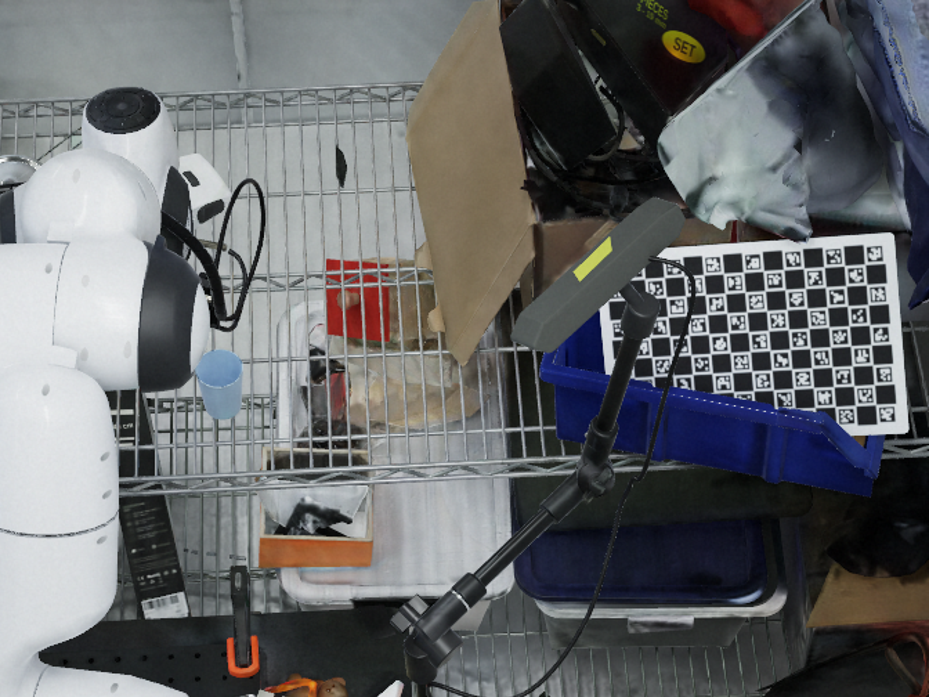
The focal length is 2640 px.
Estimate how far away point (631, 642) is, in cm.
322.9
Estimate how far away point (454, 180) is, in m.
2.823
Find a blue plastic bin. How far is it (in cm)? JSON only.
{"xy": [751, 423], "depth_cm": 259.8}
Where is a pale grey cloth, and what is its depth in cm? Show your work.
Location: (772, 154)
Opposite edges: (697, 218), (855, 77)
Size in pixels = √((855 − 697)² + (218 − 77)²) = 212 px
Real size ≈ 21.0 cm
Depth = focal length × real size / size in pixels = 2640 × 21.0 / 212 = 261.5 cm
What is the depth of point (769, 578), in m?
3.102
